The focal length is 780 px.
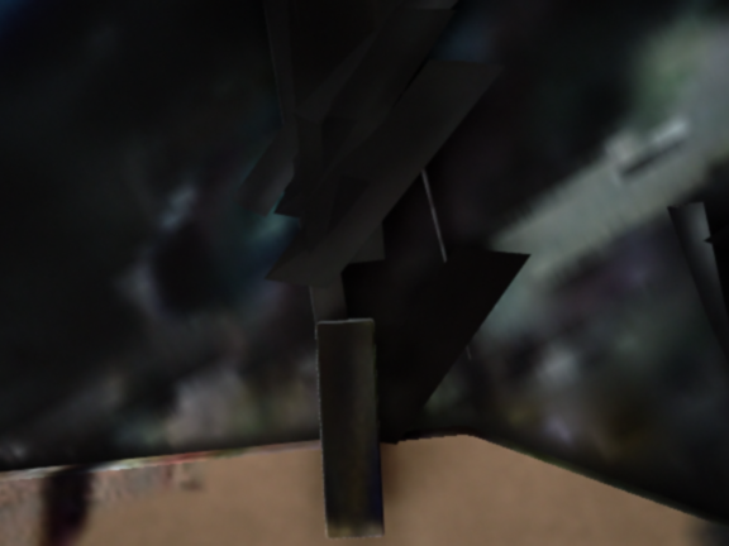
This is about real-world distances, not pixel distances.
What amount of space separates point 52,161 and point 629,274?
0.12m

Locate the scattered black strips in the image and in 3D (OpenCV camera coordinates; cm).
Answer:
(362, 178), at (0.0, -1.8, 14.6)

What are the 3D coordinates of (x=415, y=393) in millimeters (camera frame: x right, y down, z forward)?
(10, 24, 153)

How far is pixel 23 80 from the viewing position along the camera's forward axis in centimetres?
14.7

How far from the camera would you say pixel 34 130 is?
0.15 meters

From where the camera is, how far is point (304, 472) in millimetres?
156

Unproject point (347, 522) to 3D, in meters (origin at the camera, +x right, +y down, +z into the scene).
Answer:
(-0.003, 0.047, 0.145)

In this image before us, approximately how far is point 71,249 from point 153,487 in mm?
50

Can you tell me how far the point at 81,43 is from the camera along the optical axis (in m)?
0.15

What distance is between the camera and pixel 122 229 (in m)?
0.15

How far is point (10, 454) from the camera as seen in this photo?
0.16m

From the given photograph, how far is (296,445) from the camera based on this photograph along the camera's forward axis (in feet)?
0.51

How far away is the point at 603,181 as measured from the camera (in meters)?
0.15

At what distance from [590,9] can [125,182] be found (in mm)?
94

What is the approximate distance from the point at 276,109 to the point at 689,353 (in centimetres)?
9.5
